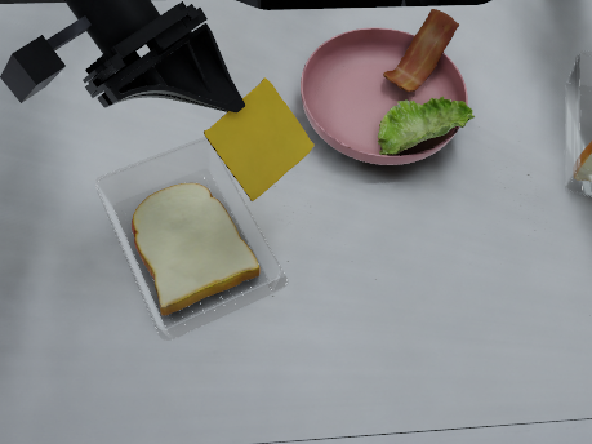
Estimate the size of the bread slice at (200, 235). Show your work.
Actual span ≈ 10.3 cm
Endpoints: (143, 261), (233, 222)
Span in pixels = sqrt((233 - 143)^2 + (261 - 222)^2) = 98 px
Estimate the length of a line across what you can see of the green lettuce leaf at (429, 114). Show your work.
Actual span ≈ 10.7 cm
Endpoints: (378, 135), (462, 101)
Span in pixels = sqrt((462 - 378)^2 + (135 - 101)^2) = 91 px
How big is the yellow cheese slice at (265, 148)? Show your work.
Actual span ≈ 7.4 cm
Endpoints: (239, 111), (284, 174)
Span in pixels = sqrt((284 - 239)^2 + (174 - 111)^2) = 77 px
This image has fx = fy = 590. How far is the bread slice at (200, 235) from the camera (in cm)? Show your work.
Distance from the camera = focal length * actual span / span in pixels = 590 * 10.3 / 98 = 62.0 cm
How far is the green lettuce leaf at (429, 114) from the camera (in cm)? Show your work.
Distance from the camera = focal length * actual span / span in pixels = 590 * 10.7 / 91 = 69.4 cm
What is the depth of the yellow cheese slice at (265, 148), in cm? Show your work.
Distance from the camera = focal length * actual span / span in pixels = 590 * 7.4 / 77 = 56.7 cm
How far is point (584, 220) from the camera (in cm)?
68.5
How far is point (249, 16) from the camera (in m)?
0.827
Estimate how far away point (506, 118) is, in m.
0.754
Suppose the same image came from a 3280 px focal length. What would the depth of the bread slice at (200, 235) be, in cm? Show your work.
Distance from the camera = focal length * actual span / span in pixels = 3280 * 10.3 / 98 = 344.7 cm
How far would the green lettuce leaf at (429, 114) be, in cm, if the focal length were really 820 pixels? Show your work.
Distance from the camera = focal length * actual span / span in pixels = 820 * 10.7 / 91 = 96.4 cm
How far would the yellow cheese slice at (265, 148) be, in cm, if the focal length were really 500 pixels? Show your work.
Distance from the camera = focal length * actual span / span in pixels = 500 * 7.4 / 77 = 48.1 cm
